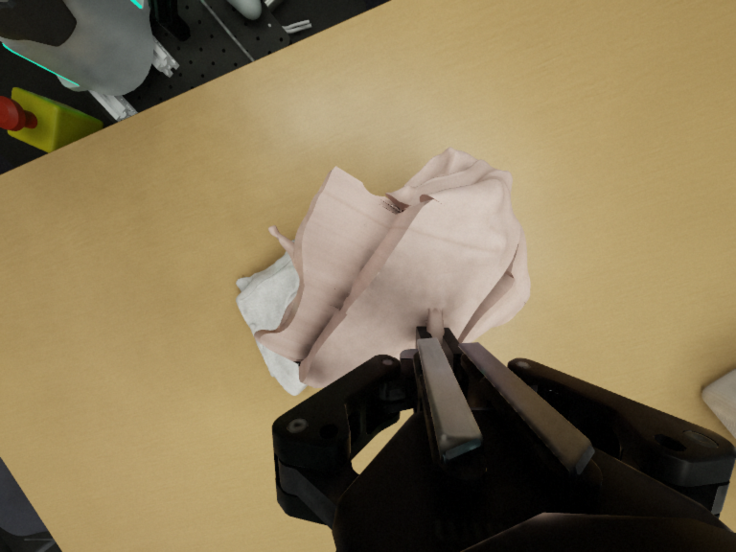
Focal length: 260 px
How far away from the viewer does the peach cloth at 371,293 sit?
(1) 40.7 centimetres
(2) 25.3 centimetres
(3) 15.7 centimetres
3
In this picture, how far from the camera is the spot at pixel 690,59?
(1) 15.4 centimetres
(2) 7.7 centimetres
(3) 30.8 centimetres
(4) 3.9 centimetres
3
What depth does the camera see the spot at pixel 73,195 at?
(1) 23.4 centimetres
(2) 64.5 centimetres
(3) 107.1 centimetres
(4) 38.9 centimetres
4
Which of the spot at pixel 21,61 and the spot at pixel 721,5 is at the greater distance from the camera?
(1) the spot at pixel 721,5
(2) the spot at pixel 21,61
2
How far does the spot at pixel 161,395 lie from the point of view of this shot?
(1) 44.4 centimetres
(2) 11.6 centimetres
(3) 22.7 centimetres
1
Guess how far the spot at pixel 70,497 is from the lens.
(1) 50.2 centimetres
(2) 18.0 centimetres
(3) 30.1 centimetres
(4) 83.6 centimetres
1
